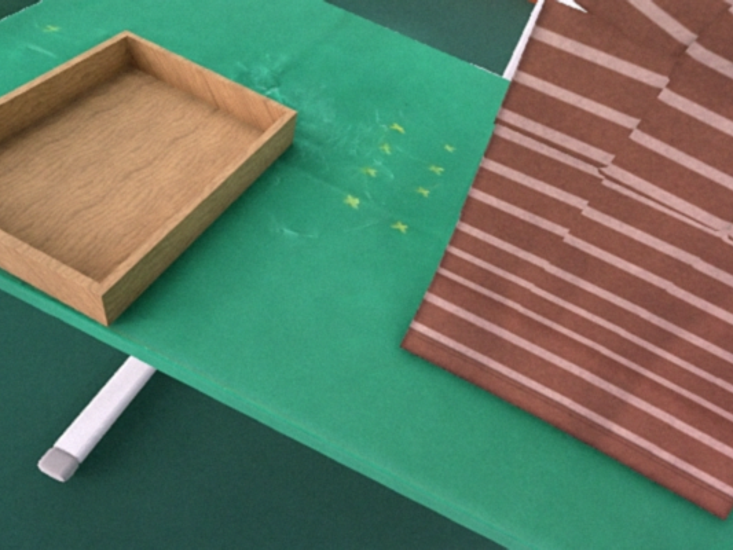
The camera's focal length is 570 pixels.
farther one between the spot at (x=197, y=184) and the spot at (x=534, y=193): spot at (x=197, y=184)
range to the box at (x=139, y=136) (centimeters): 55.7
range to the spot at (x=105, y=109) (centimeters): 57.1
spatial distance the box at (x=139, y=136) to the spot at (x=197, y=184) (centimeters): 8.4
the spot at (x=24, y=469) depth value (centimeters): 96.6
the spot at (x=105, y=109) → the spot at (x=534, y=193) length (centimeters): 43.5
